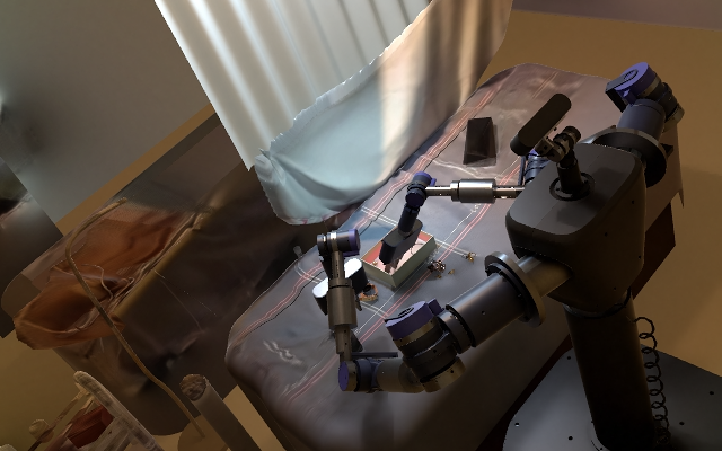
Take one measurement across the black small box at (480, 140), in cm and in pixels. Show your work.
Real size ≈ 10.3 cm
Endpoints: (466, 140), (495, 140)
Size in the image = 495 − 466 = 29 px
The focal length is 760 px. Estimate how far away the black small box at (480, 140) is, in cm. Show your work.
Distance from the camera = focal length × real size / size in the image = 760 × 10.3 / 29 = 269.9 cm
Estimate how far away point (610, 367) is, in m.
1.83
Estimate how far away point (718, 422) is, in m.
2.06
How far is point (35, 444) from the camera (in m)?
2.33
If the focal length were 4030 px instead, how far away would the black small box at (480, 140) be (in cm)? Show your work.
Distance from the camera = focal length × real size / size in the image = 4030 × 10.3 / 29 = 1431.3 cm
